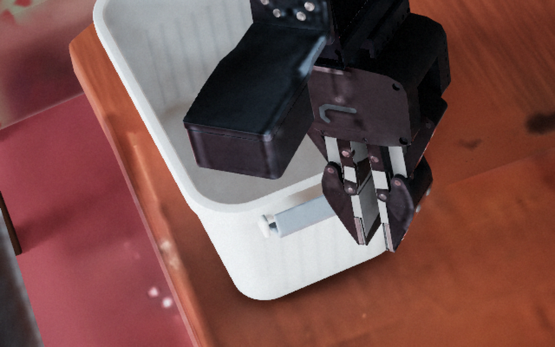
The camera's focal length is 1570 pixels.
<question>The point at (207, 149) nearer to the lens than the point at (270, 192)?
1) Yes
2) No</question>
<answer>1)</answer>
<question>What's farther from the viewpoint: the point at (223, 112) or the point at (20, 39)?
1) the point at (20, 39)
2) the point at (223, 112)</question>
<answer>1)</answer>
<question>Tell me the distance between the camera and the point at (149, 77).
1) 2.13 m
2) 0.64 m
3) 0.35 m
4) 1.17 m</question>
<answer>4)</answer>
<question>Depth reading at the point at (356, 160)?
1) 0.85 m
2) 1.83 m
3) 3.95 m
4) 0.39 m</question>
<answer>1)</answer>
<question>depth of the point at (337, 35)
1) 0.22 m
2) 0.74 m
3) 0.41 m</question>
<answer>2)</answer>
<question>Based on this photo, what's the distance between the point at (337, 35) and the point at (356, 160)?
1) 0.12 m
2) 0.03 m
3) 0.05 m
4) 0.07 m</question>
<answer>1)</answer>
